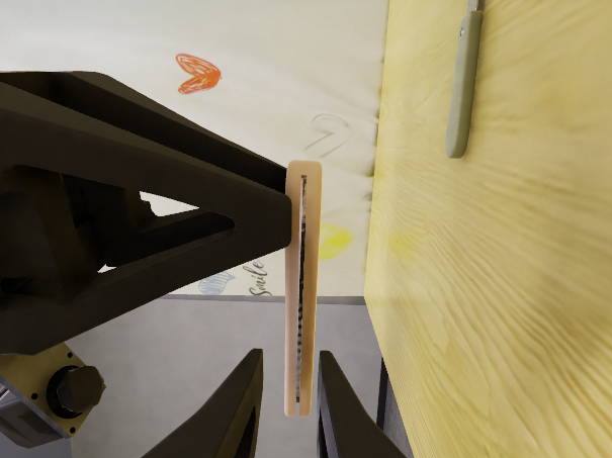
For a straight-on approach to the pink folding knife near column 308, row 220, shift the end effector 5 mm to the right and 40 mm up.
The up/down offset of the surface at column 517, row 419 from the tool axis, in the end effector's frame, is 92 mm down.
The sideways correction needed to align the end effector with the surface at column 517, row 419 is 115 mm to the right.
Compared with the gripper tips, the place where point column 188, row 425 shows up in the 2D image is lower.
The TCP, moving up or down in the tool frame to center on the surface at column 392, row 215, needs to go 107 mm down.
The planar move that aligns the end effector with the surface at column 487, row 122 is 123 mm to the right and 47 mm up.
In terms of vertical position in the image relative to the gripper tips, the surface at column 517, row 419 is further down.
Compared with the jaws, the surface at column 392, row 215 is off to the right.
